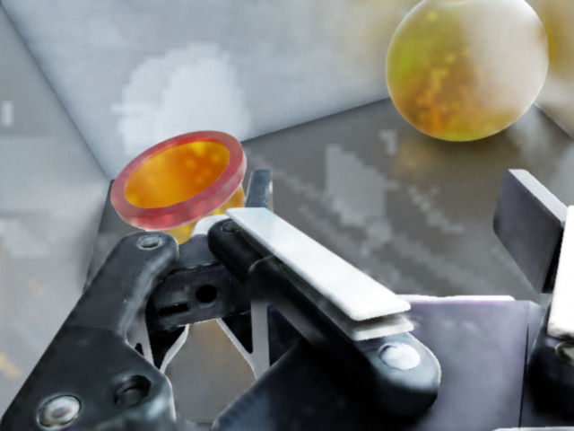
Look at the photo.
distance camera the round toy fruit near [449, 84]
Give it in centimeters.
About 21.2 cm

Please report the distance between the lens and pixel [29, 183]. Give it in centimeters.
About 22.3 cm

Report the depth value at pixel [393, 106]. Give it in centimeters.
About 29.1 cm

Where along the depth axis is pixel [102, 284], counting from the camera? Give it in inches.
About 4.0 in

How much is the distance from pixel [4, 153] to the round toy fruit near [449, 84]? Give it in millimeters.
About 187 mm

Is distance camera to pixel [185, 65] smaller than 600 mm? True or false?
True

